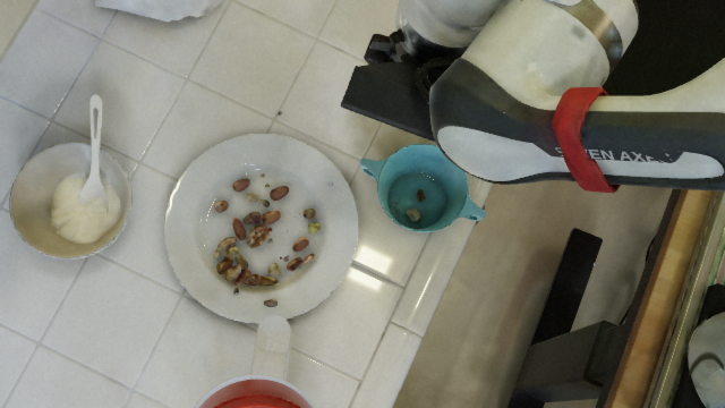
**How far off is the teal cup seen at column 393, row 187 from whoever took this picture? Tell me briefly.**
The depth is 101.0 centimeters.

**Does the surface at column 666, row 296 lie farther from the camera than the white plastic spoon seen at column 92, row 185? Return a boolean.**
true

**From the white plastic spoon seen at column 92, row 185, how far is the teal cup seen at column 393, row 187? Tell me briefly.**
Roughly 33.0 centimeters in a straight line.

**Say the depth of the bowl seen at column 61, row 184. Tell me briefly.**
The bowl seen at column 61, row 184 sits about 98.0 centimeters away.

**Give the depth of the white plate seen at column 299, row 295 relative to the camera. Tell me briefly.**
About 96.2 centimeters from the camera.

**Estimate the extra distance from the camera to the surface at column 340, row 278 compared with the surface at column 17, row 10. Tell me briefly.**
It's 45.9 centimeters deeper.

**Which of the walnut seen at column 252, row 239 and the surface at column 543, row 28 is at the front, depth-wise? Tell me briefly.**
Going with the surface at column 543, row 28.

